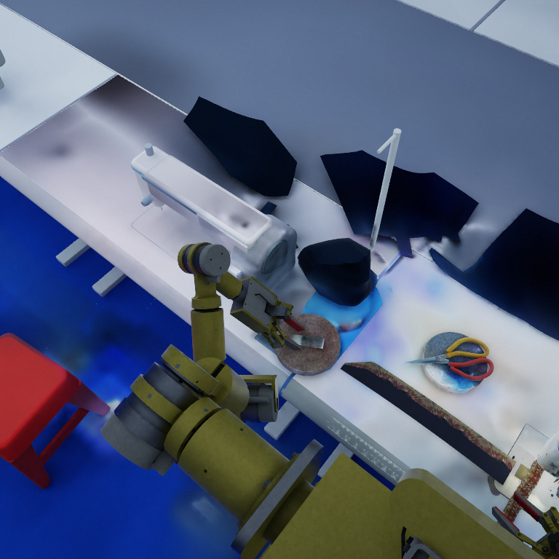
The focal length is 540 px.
### Measure the straight-line distance from the sewing machine @ x=275, y=257 to the red stool @ x=29, y=381.
(a) 4.17 m (b) 2.01 m (c) 0.97 m
(c) 0.97 m

### Which of pixel x=177, y=223 and pixel x=110, y=453 is the camera farther from?
(a) pixel x=177, y=223 (b) pixel x=110, y=453
(b) pixel x=110, y=453

### Tell me the distance from the camera to the sewing machine @ x=275, y=257.
(a) 0.76 m (b) 2.25 m (c) 1.31 m (d) 0.44 m
(c) 1.31 m

### Estimate the distance between the camera and the black bag @ x=347, y=258.
(a) 0.77 m (b) 0.28 m (c) 0.46 m (d) 1.28 m
(d) 1.28 m

### Need depth of the red stool @ x=29, y=381 from the camera.
(a) 0.46 m (b) 1.73 m (c) 0.71 m (d) 1.11 m
(b) 1.73 m

### depth check: pixel x=126, y=297 vs pixel x=476, y=134, which is farther
(a) pixel x=126, y=297 (b) pixel x=476, y=134
(a) pixel x=126, y=297

### What's the distance from my viewpoint to the dark fabric @ x=262, y=168?
(a) 1.61 m (b) 0.63 m (c) 1.01 m (d) 0.39 m
(a) 1.61 m

